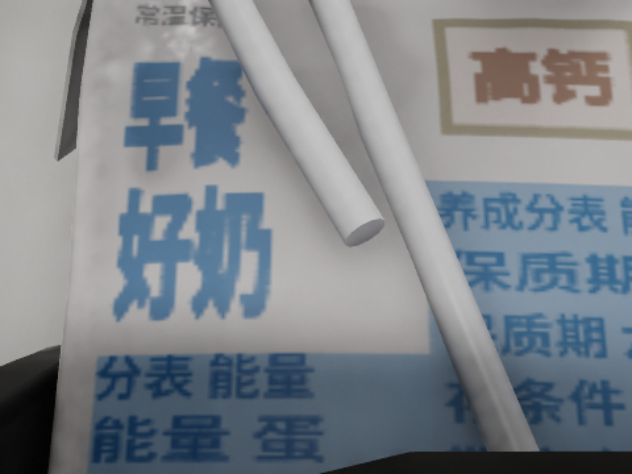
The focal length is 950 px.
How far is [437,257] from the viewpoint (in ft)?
0.29

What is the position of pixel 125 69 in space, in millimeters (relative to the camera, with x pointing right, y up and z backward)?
(-20, 17, -98)

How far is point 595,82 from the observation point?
97mm

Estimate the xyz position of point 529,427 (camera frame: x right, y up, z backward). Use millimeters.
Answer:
(19, -17, -85)

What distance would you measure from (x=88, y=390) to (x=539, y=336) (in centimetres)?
4.1

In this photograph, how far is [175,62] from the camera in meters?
0.10

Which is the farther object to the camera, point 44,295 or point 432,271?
point 44,295

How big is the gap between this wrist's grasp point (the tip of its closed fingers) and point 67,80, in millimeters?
55

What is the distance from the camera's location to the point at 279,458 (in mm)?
83

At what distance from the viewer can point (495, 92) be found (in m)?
0.10

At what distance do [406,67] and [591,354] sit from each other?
0.110ft

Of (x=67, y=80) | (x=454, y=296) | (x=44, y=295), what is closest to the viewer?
(x=454, y=296)

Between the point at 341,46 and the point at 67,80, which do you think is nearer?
the point at 341,46

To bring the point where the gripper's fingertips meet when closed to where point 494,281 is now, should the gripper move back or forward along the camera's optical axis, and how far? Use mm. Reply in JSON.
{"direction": "back", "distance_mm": 25}

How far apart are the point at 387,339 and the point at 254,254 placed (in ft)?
0.05

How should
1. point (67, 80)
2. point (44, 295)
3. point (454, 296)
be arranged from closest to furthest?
1. point (454, 296)
2. point (67, 80)
3. point (44, 295)

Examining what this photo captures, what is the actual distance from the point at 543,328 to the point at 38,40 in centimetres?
10.1

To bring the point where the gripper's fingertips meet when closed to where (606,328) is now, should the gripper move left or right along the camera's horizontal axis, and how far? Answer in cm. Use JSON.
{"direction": "right", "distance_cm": 2.0}

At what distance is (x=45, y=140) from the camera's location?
0.488ft

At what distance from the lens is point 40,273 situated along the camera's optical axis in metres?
0.14

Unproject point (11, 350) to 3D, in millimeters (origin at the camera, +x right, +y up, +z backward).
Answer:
(-45, -17, -140)

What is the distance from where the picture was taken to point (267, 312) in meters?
0.09

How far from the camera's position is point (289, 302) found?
0.287ft

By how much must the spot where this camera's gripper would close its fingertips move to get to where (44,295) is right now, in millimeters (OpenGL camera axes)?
(-47, 12, -29)

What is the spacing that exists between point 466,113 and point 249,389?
0.114 feet

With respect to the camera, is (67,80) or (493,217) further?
(67,80)
